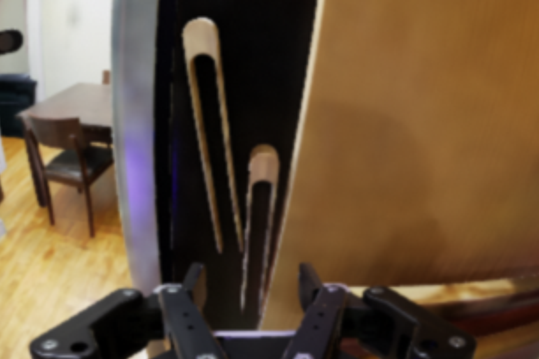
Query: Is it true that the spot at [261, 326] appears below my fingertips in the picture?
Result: yes
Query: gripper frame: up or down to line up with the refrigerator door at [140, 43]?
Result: up
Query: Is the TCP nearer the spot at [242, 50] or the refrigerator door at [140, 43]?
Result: the spot at [242, 50]
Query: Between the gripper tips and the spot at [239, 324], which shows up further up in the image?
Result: the gripper tips
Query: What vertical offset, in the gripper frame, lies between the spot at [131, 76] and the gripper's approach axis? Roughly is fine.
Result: up 14 cm
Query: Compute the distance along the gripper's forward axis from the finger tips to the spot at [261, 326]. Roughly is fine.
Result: 20 cm
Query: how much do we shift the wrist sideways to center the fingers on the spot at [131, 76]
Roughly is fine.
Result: left 10 cm
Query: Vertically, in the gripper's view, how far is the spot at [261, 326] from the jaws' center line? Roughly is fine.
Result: down 16 cm
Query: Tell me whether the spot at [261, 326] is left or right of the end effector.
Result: right
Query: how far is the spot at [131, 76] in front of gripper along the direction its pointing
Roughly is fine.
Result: 9 cm
